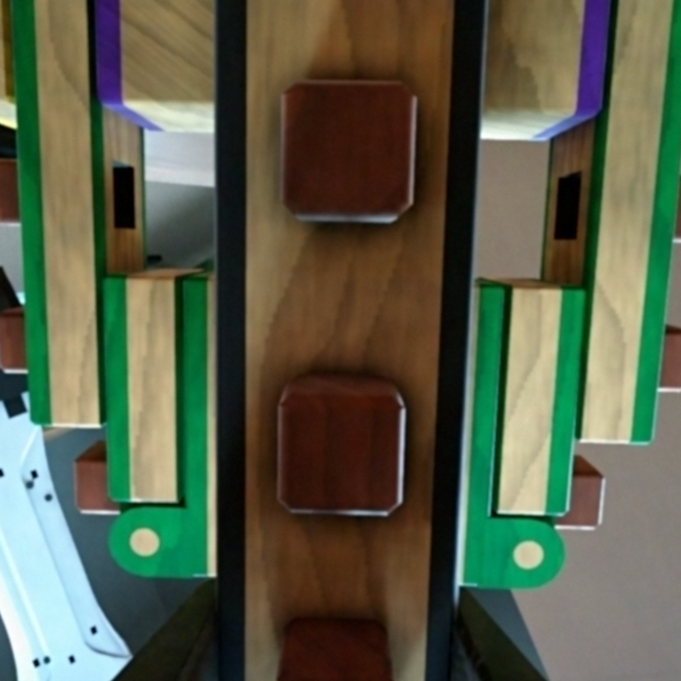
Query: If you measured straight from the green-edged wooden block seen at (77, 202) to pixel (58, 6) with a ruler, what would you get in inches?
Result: 1.4 inches
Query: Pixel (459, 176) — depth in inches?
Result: 2.9 inches
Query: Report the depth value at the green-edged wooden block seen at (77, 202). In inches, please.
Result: 4.7 inches
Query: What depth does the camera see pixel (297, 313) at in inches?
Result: 3.0 inches
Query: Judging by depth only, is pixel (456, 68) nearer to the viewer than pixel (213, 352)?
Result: yes
